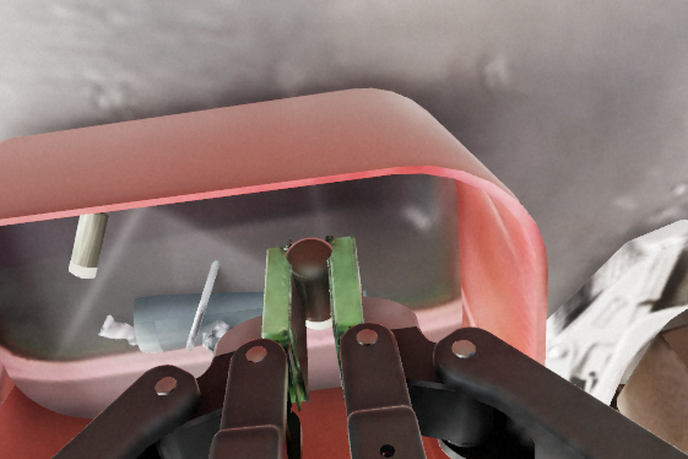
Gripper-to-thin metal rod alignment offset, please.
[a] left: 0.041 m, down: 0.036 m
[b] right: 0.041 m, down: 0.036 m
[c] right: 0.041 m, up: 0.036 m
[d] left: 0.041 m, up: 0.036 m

a

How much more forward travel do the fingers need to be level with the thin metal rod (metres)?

0.011 m

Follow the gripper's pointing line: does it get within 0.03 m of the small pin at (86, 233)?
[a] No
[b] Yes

a

